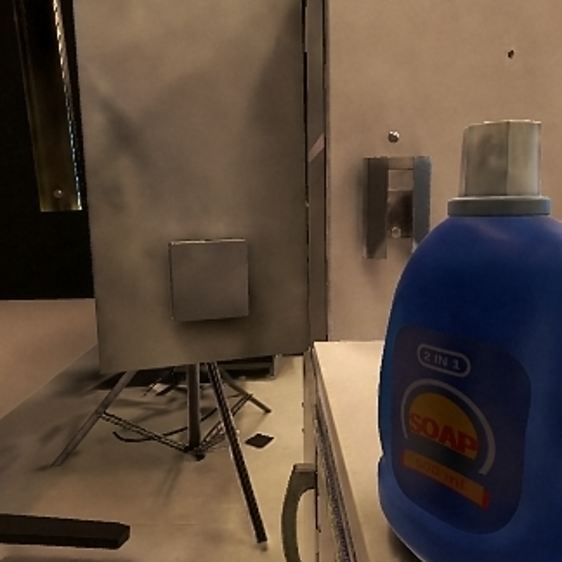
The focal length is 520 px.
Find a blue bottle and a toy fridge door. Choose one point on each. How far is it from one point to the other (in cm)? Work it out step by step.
Blue bottle: at (524, 392), depth: about 12.1 cm
Toy fridge door: at (156, 148), depth: about 57.6 cm
Gap across the image: about 27.2 cm
Depth gap = 57.6 - 12.1 = 45.5 cm
Total distance = sqrt(gap across the image^2 + depth gap^2) = sqrt(27.2^2 + 45.5^2) = 53.0 cm
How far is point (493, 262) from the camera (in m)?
0.123
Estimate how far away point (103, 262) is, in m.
0.575
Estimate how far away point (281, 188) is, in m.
0.624
